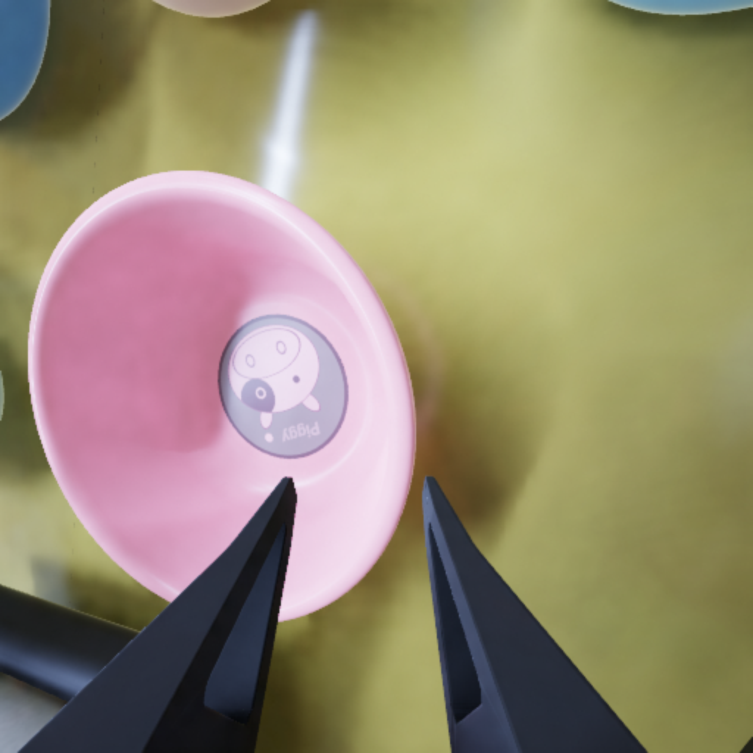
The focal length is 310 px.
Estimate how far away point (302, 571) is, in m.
0.240
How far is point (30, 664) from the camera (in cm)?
33.7
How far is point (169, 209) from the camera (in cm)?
20.9
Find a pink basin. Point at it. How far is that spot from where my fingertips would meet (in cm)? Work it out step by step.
Where the fingertips would meet: pixel (359, 485), depth: about 11.8 cm
Pink basin: pixel (143, 384), depth: about 32.1 cm
Ahead = object depth - fingertip depth = 32.1 - 11.8 = 20.3 cm
Right of the fingertips: about -23.7 cm
Down from the fingertips: about -3.3 cm
Total distance = sqrt(ahead^2 + right^2 + down^2) = sqrt(20.3^2 + (-23.7)^2 + (-3.3)^2) = 31.4 cm
